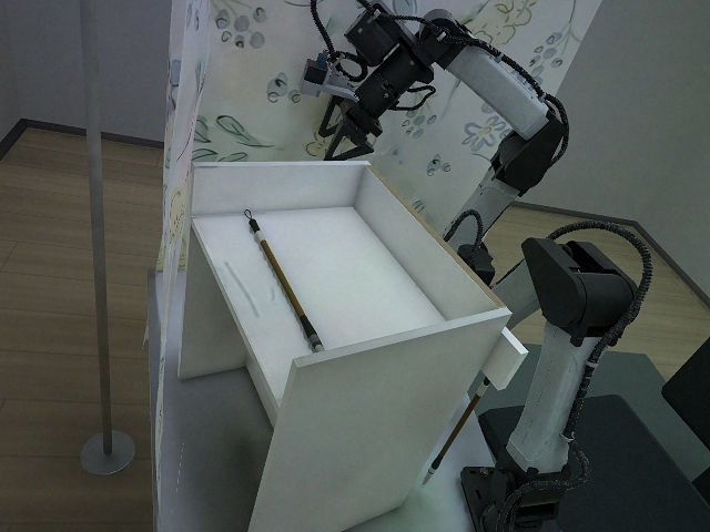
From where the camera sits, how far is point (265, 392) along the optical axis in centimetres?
82.0

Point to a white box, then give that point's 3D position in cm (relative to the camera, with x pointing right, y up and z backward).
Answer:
(336, 241), at (-2.4, 3.3, -69.2)

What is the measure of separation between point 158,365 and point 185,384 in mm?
58

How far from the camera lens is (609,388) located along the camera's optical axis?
2.223 metres

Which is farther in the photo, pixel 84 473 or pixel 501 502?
pixel 84 473

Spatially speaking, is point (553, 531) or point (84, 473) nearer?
point (553, 531)

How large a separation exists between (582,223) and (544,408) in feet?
0.758

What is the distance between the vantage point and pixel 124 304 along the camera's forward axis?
6.277ft

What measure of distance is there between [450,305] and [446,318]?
1.9cm

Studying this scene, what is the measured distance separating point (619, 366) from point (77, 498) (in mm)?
2150

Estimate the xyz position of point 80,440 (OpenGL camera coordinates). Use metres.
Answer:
(-0.771, -0.491, -1.482)

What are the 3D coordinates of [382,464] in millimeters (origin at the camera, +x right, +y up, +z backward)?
(33, -240, -635)

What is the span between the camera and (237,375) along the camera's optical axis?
0.879 metres

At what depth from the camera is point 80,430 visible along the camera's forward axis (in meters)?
1.504

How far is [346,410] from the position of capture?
505 mm

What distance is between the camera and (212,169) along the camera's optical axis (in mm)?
628

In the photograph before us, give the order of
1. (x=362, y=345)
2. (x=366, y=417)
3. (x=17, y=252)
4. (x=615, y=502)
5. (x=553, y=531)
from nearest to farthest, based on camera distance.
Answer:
1. (x=362, y=345)
2. (x=366, y=417)
3. (x=553, y=531)
4. (x=615, y=502)
5. (x=17, y=252)

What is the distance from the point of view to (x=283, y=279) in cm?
58.9

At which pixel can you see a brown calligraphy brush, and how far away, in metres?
(257, 233), 0.647 metres
